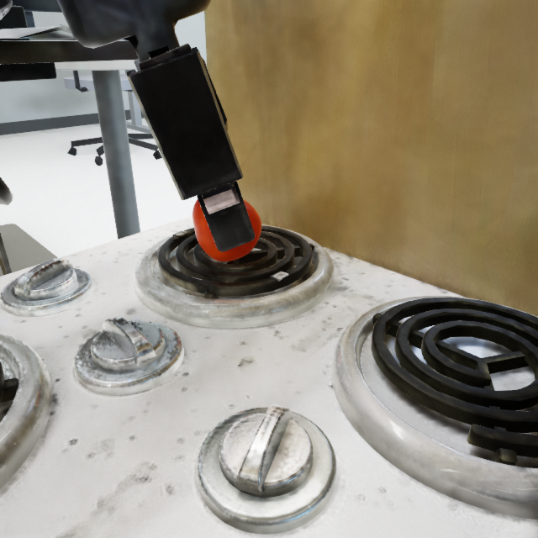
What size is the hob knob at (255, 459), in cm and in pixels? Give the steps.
True span ~ 3.4 cm
Edges: (223, 474), (308, 435)
Span in pixels = sqrt((308 - 223)**2 + (474 - 435)**2) = 94 px
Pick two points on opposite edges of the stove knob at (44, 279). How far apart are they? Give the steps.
True span ~ 2.2 cm
Edges: (39, 264), (50, 297)
Span in pixels = sqrt((50 - 39)**2 + (297 - 264)**2) = 35 px
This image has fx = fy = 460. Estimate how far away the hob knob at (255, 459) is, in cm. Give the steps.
Distance = focal length * true span / span in pixels = 460 * 3.4 / 94 = 16.6 cm
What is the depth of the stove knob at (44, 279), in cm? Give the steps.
Distance = focal length * true span / span in pixels = 460 * 2.2 / 35 = 28.9 cm
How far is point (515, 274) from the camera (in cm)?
26.3
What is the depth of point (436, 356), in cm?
20.6
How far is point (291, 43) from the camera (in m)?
0.317
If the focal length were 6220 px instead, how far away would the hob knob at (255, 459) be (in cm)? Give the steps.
Distance = focal length * true span / span in pixels = 6220 * 3.4 / 94 = 225.0 cm
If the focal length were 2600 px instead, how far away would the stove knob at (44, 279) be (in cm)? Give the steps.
Distance = focal length * true span / span in pixels = 2600 * 2.2 / 35 = 163.4 cm
